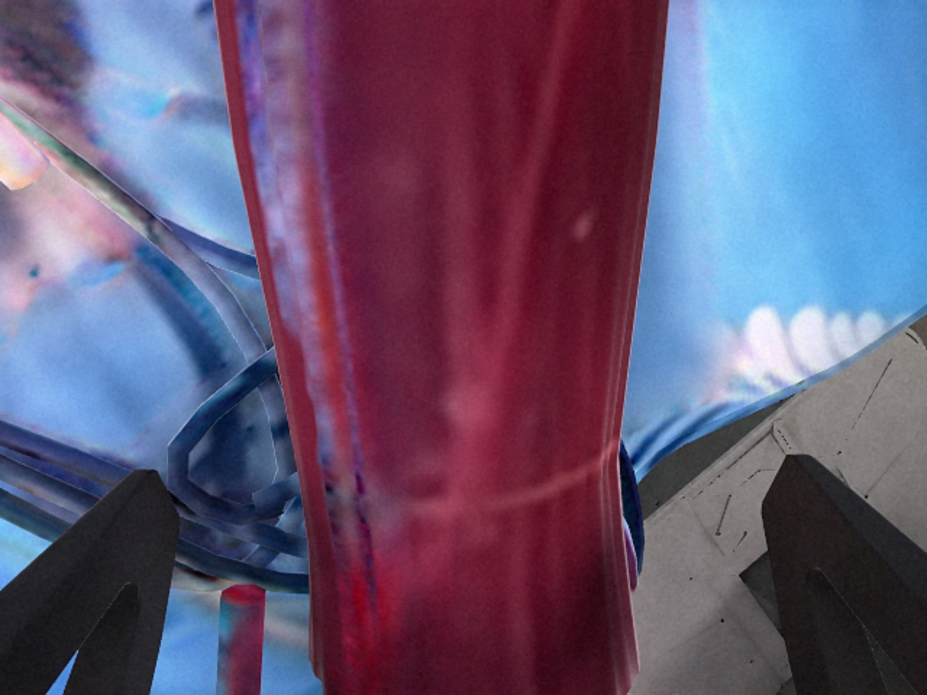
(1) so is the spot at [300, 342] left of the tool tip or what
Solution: Yes.
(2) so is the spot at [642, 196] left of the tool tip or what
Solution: No.
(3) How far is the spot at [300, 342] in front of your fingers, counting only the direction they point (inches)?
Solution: 0.4 in.
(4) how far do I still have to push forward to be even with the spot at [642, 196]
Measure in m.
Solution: 0.033 m.
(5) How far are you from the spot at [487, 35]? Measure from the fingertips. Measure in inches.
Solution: 2.4 in.
